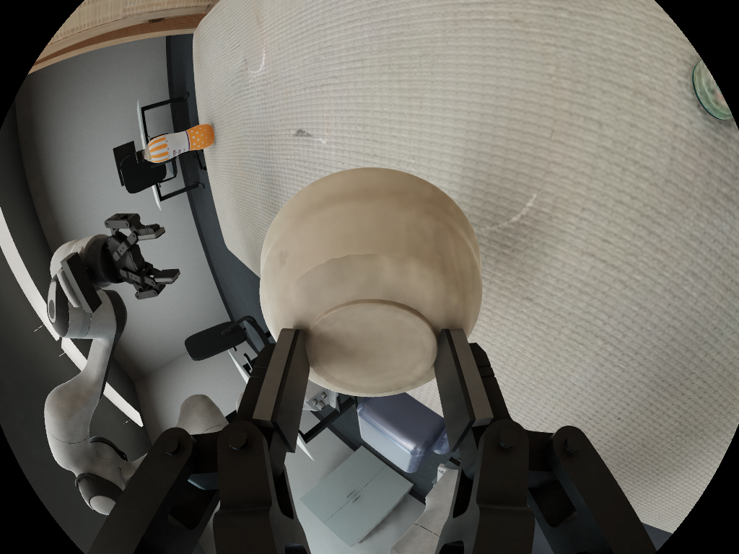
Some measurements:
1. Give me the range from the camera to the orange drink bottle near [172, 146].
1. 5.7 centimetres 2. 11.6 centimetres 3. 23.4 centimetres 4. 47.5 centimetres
4
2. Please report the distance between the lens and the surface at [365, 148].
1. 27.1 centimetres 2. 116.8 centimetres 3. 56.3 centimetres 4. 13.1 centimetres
1
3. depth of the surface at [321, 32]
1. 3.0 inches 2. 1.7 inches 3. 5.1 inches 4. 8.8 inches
4
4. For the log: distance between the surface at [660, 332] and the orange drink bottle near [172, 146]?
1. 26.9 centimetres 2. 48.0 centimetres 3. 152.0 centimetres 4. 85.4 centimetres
4
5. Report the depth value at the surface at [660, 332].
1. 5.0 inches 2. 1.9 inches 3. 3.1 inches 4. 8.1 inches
1
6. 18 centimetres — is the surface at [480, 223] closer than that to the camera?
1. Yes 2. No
2
